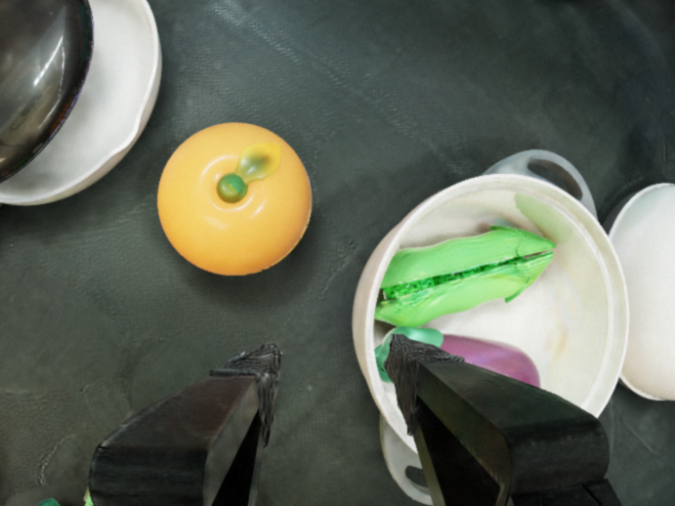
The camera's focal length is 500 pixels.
Calculate the gripper-frame translation, excluding approach, that aligns the gripper with the toy orange at column 254, row 217.
(a) left 2.5 cm, up 3.0 cm
(b) right 2.5 cm, down 3.0 cm
(c) right 2.5 cm, up 3.0 cm
(d) left 2.5 cm, down 3.0 cm
Answer: (a)
How far to the left or right of where the gripper is pointing is the toy pea pod at column 434, row 255?
(a) right 4.6 cm
(b) left 4.6 cm
Answer: (a)
to get to point column 640, row 366, which way does the gripper go and how far on each axis
(a) right 15.8 cm, up 4.7 cm, forward 4.1 cm
(b) left 15.8 cm, up 4.7 cm, forward 4.1 cm
(c) right 15.8 cm, down 4.7 cm, forward 4.1 cm
(d) left 15.8 cm, down 4.7 cm, forward 4.1 cm
Answer: (c)
Give the depth of the toy pea pod at column 434, row 255 relative to the camera.
(a) 10.6 cm
(b) 20.4 cm
Answer: (b)
How much more must the gripper move forward for its fingers to be level with the toy orange at column 254, row 217?
(a) 7.4 cm
(b) 3.6 cm
Answer: (b)
